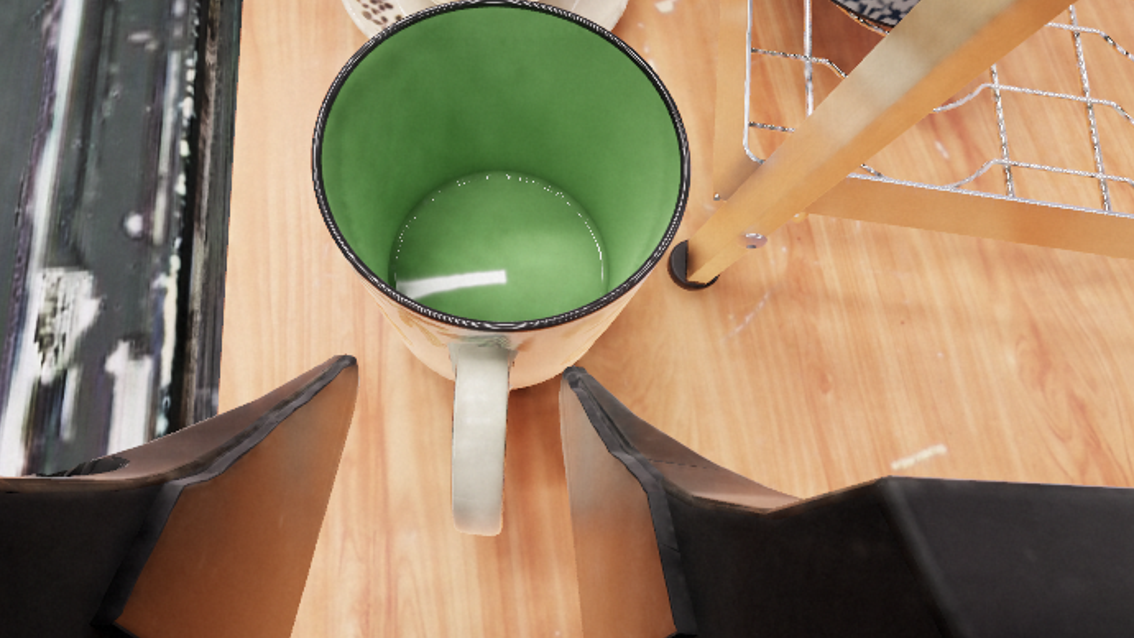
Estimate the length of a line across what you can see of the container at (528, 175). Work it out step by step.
Actual size ≈ 9.2 cm
Edge pixels: (310, 148), (609, 325)
Apparent size = √((609 - 310)² + (325 - 148)²) = 347 px
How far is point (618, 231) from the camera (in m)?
0.225
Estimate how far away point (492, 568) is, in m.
0.220
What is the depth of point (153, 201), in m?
0.261
